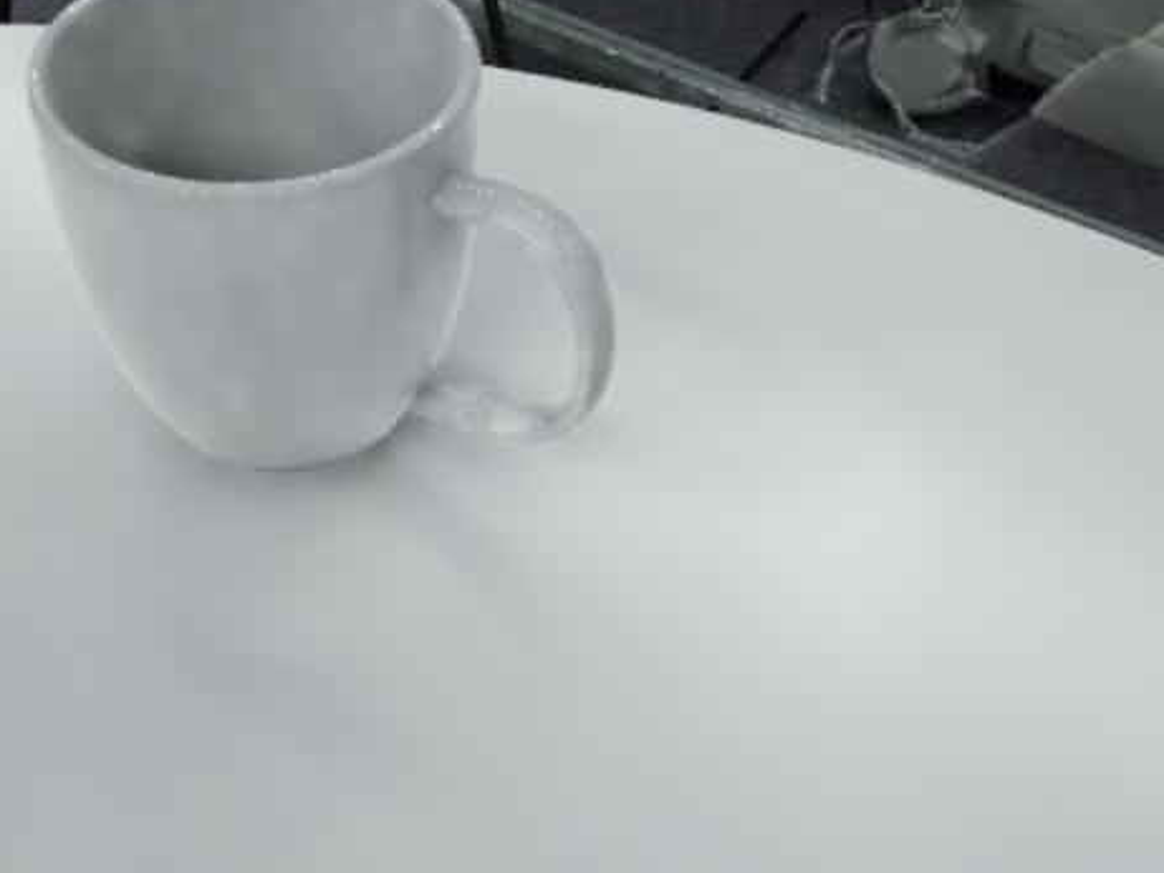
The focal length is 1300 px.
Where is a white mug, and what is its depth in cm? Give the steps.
Location: (314, 316)
Edges: (73, 271), (479, 170)
Size in pixels = √((479 − 73)² + (271 − 170)²) = 418 px
Physical size ≈ 8.3 cm
Depth = focal length × physical size / size in pixels = 1300 × 8.3 / 418 = 25.8 cm
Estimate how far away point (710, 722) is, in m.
0.262
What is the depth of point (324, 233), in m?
0.238
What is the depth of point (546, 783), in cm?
25.1
